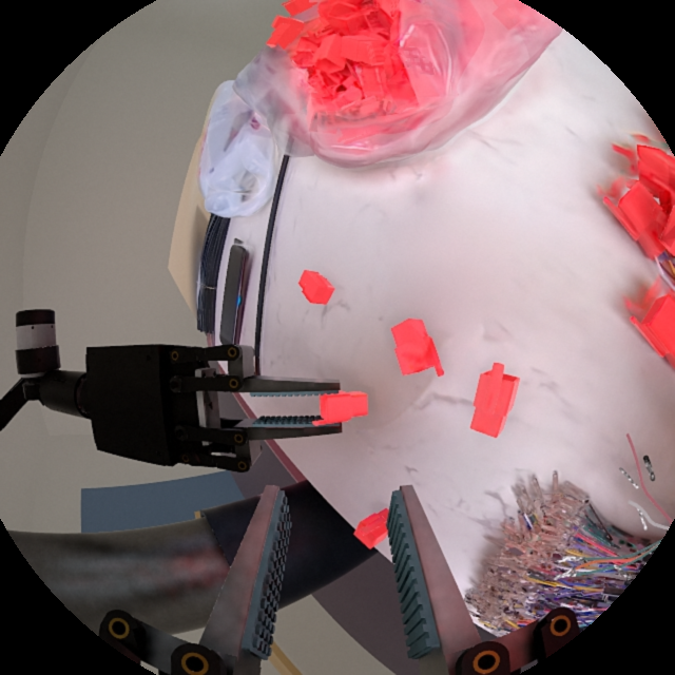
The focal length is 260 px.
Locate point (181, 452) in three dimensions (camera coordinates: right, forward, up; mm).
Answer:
(-116, 160, -86)

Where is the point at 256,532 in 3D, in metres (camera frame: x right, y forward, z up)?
(-0.024, 0.062, -0.059)

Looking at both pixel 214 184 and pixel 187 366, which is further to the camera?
pixel 214 184

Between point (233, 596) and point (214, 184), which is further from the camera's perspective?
point (214, 184)

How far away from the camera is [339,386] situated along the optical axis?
0.17 meters

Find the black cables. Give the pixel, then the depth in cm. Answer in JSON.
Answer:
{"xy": [213, 264], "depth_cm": 48.1}

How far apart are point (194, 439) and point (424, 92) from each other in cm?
23.8

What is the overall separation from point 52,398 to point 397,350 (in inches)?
12.86

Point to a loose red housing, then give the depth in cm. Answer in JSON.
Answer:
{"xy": [416, 345], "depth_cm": 13.7}

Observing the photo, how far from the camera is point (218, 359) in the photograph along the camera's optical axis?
16.1cm

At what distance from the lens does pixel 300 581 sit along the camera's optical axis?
194mm

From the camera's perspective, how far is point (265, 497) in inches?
3.05

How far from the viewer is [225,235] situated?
1.490ft

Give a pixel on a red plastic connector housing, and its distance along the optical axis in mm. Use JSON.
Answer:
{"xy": [496, 413], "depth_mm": 104}

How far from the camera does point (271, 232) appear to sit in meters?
0.29

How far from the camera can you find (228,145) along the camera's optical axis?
0.988 ft

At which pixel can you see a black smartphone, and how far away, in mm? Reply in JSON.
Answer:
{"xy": [244, 259], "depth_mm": 339}

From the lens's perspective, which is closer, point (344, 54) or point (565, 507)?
point (565, 507)

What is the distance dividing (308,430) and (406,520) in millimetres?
105

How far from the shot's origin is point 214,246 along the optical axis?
46.4cm

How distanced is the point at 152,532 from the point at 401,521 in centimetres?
28.6
